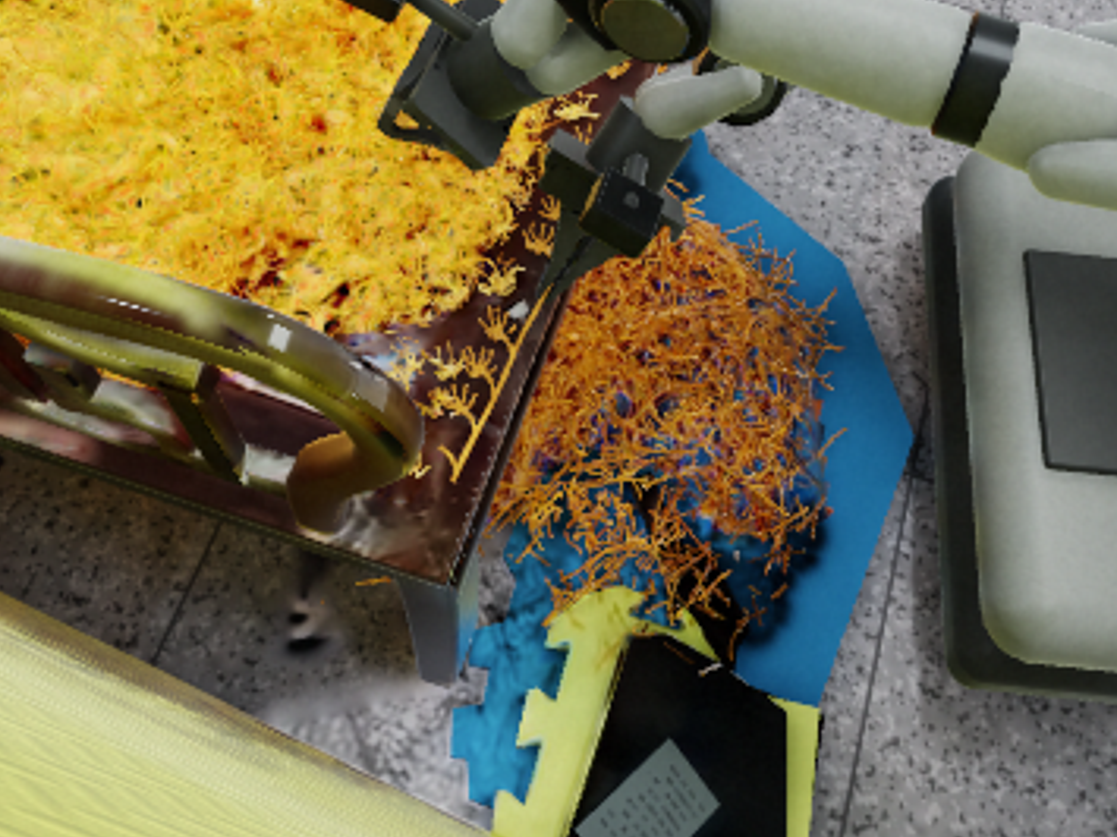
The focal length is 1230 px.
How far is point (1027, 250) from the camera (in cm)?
105.9
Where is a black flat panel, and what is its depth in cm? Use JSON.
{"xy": [700, 759], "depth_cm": 98.3}
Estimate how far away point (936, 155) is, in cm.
135.9
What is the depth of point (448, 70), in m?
0.720
